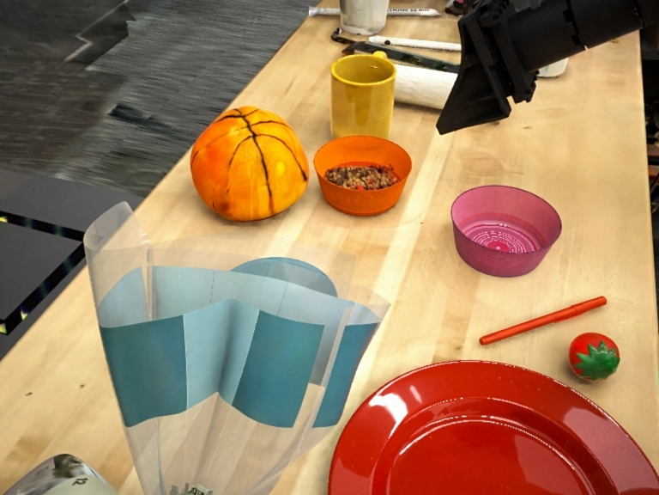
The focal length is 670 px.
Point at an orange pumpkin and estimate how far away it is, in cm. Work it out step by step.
Position in the image: (234, 154)
Opposite edges: (216, 118), (280, 213)
Size in pixels = sqrt((280 - 216)^2 + (213 - 118)^2) = 115 px
Real size: about 13.0 cm
Distance = focal length * real size / size in pixels = 670 * 13.0 / 115 = 75.7 cm
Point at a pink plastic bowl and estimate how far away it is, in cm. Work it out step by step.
Position in the image: (484, 221)
Opposite edges: (453, 231), (560, 231)
Size in pixels = 560 - 453 = 107 px
Real size: about 11.8 cm
Distance = focal length * real size / size in pixels = 670 * 11.8 / 107 = 73.9 cm
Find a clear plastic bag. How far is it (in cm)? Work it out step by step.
Position in the image: (237, 397)
Opposite edges: (101, 340), (348, 395)
Size in pixels = sqrt((348 - 101)^2 + (395 - 340)^2) = 253 px
Real size: about 14.4 cm
Distance = focal length * real size / size in pixels = 670 * 14.4 / 253 = 38.1 cm
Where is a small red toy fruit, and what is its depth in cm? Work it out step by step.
Position in the image: (586, 349)
Opposite edges: (594, 332), (594, 381)
Size in pixels = 381 - 332 = 49 px
Real size: about 4.3 cm
Distance = focal length * real size / size in pixels = 670 * 4.3 / 49 = 58.8 cm
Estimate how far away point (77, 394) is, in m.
0.60
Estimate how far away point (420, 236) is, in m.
0.78
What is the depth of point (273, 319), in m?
0.36
